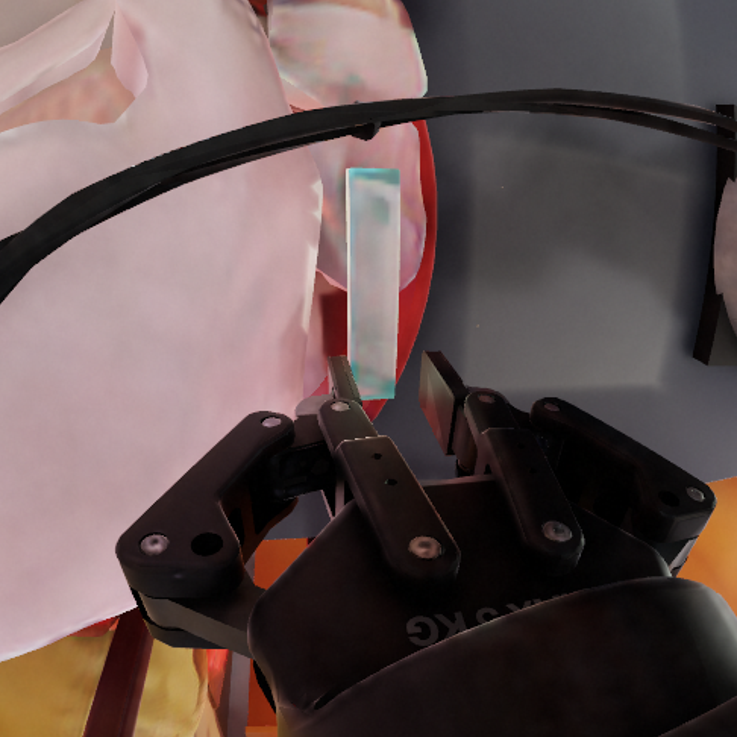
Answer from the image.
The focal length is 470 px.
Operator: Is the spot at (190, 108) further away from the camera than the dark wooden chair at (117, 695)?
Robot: no
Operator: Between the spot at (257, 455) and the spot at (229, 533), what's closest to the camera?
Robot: spot at (229, 533)
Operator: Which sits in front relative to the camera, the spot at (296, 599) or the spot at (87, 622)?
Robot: spot at (296, 599)
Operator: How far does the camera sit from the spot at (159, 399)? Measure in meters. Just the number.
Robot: 0.107
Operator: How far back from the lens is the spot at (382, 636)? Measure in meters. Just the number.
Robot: 0.063
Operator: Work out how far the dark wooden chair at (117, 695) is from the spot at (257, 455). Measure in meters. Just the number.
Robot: 0.220
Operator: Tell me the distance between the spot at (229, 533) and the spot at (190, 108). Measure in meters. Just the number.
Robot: 0.090
